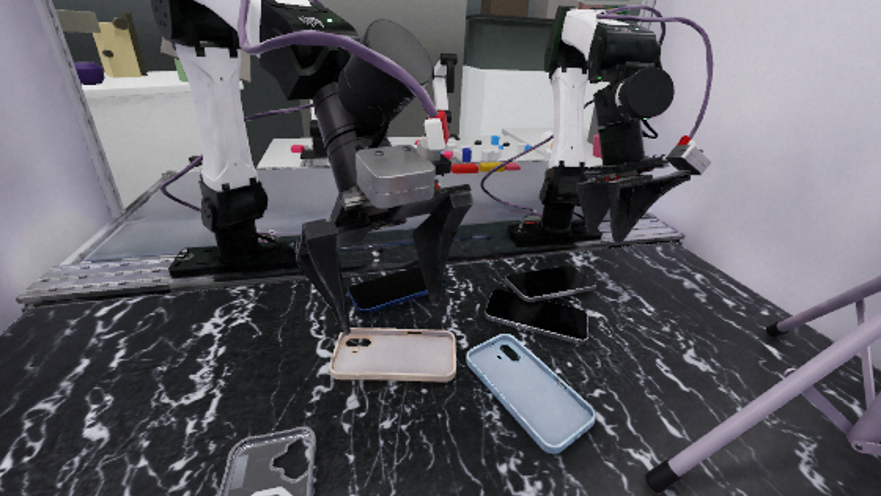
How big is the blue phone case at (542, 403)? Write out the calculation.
Actual span ~ 15.5 cm
Opposite edges: (482, 343), (577, 438)
Span in the image = sqrt((577 - 482)**2 + (438 - 343)**2) = 134 px
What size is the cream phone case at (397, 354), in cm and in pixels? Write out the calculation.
Actual span ~ 15.5 cm
Opposite edges: (333, 352), (456, 356)
Span in the image = sqrt((456 - 333)**2 + (356 - 352)**2) = 123 px
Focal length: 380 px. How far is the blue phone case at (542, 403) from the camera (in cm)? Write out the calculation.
Distance = focal length * actual span / span in the image = 380 * 15.5 / 134 = 44.0 cm
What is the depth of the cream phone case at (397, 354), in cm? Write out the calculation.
Distance = focal length * actual span / span in the image = 380 * 15.5 / 123 = 47.9 cm
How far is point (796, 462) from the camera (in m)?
0.39
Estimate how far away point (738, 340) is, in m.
0.55
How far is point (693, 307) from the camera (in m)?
0.61
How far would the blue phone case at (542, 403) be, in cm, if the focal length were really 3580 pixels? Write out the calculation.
Distance = focal length * actual span / span in the image = 3580 * 15.5 / 134 = 414.1 cm
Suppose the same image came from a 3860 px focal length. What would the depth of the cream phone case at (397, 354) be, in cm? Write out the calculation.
Distance = focal length * actual span / span in the image = 3860 * 15.5 / 123 = 486.4 cm
